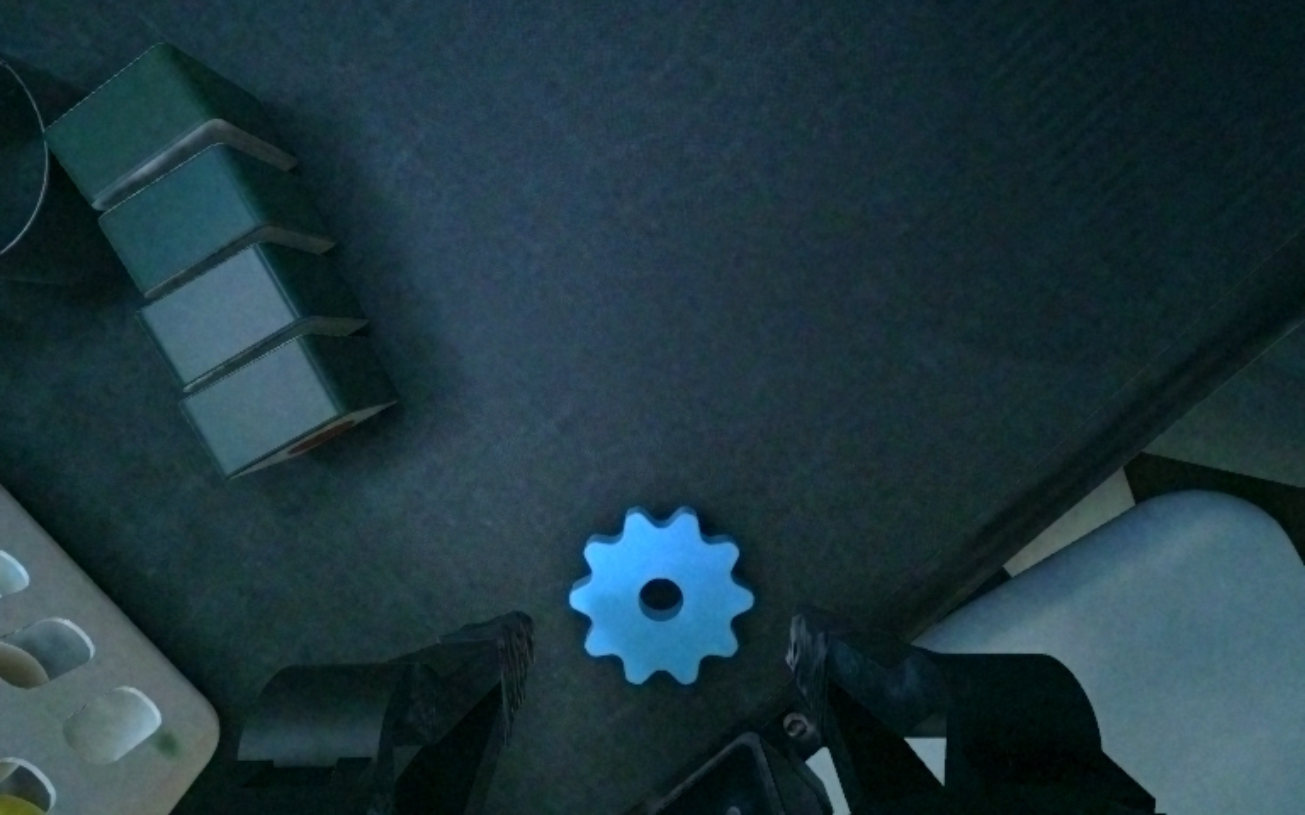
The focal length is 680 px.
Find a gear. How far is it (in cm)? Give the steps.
Pixel: (661, 552)
Edge pixels: (569, 595), (752, 595)
Apparent size = 752 − 569 = 183 px
Actual size ≈ 5.3 cm
Distance = focal length × actual size / apparent size = 680 × 5.3 / 183 = 19.7 cm
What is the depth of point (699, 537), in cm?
19.3
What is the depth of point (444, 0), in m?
0.189
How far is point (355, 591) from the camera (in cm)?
20.5
